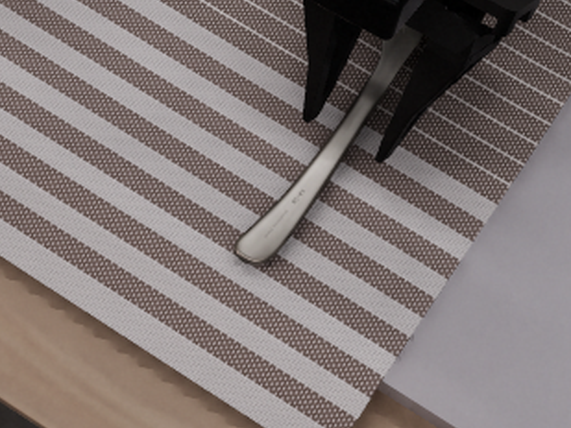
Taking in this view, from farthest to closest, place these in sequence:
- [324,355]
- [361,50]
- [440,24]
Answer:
[361,50], [324,355], [440,24]

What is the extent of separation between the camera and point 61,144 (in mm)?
768

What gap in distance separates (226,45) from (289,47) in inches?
1.23

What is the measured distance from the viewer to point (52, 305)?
76.5 cm

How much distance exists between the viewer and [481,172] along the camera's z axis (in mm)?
760

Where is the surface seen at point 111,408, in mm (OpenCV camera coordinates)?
(-81, 92, 748)

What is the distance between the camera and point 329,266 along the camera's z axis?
745mm

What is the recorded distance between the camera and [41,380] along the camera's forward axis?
0.75 meters

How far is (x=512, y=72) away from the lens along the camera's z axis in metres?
0.78

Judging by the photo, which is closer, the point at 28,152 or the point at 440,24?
the point at 440,24

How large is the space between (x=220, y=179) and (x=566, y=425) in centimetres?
20.2

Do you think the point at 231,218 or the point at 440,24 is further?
the point at 231,218

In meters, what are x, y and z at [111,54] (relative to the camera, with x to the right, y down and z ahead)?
(-0.086, -0.079, 0.785)

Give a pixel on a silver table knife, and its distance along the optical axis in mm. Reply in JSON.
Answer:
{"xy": [279, 222], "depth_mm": 745}

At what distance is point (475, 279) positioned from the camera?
743 millimetres

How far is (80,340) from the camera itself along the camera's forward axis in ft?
2.49

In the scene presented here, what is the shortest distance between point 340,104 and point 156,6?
107 millimetres

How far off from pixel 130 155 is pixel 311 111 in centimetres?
9.3
